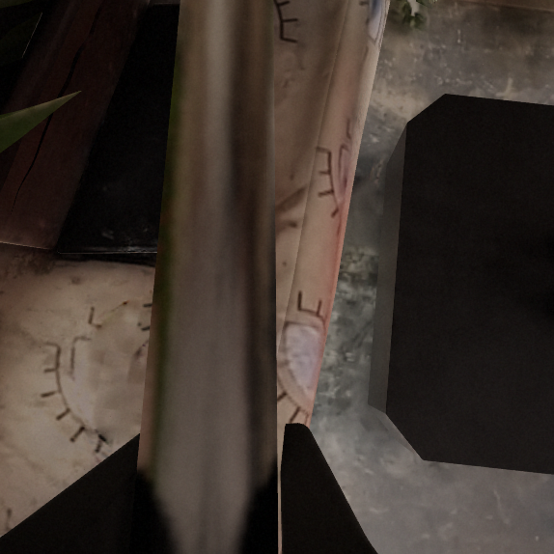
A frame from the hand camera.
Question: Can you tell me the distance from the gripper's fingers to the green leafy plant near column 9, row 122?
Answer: 64 millimetres

